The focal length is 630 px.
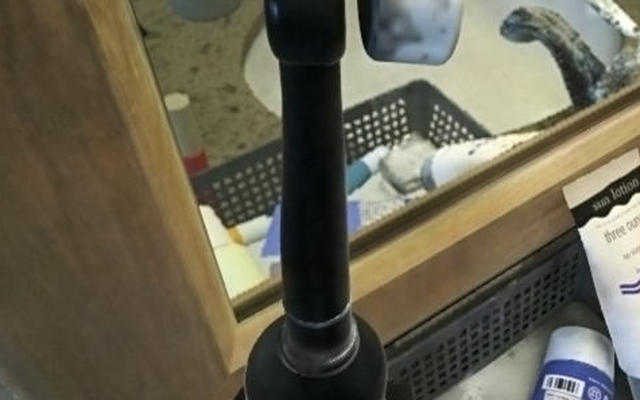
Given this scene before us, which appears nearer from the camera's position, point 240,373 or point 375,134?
point 375,134

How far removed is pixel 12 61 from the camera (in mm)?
135

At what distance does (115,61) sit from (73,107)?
0.014 meters

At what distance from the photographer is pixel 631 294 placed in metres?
0.323

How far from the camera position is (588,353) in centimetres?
34.7

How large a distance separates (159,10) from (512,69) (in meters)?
0.153

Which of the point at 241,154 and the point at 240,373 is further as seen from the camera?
the point at 240,373

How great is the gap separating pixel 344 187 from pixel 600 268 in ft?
0.926

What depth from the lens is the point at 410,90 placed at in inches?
9.01

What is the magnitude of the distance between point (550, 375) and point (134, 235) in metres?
0.261

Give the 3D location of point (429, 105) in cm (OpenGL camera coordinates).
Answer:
(4.3, 3.7, -24.0)

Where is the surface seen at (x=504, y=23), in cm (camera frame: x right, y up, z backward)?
(7.1, 6.8, -23.2)

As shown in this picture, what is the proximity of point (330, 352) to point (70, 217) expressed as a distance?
0.092 m

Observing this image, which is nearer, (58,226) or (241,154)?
(58,226)

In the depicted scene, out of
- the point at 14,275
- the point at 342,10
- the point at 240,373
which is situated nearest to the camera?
the point at 342,10

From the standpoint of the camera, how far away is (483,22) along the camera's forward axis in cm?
22.5

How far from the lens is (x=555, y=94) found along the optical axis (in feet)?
0.934

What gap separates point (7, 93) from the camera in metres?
0.139

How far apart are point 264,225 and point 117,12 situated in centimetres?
10.6

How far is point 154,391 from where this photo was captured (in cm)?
23.8

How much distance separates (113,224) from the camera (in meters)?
0.177

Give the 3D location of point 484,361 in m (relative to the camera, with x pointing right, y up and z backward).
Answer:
(0.102, -0.099, -0.385)

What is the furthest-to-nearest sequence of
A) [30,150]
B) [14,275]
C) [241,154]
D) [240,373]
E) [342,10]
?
[240,373] → [241,154] → [14,275] → [30,150] → [342,10]
